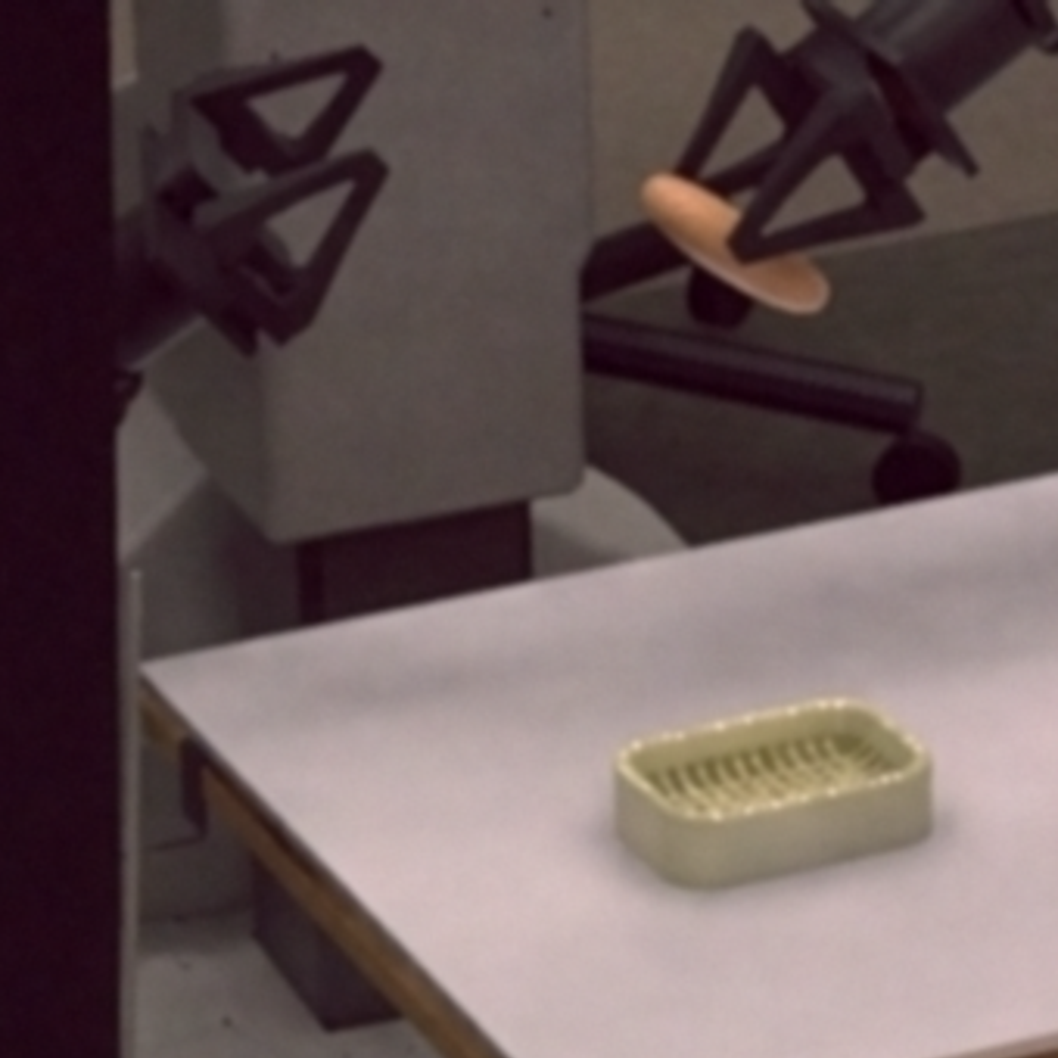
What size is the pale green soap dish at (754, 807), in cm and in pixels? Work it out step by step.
Actual span ≈ 13.6 cm
Opposite edges: (613, 830), (933, 759)
Span in pixels = √((933 - 613)² + (830 - 759)²) = 328 px
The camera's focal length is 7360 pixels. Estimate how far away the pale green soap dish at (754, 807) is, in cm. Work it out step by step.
Distance = focal length · actual span / span in pixels = 7360 · 13.6 / 328 = 305.2 cm
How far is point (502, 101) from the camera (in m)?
3.498
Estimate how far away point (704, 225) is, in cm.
303.6
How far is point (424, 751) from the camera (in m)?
3.168
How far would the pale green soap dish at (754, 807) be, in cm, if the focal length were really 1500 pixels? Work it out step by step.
Distance = focal length · actual span / span in pixels = 1500 · 13.6 / 328 = 62.2 cm
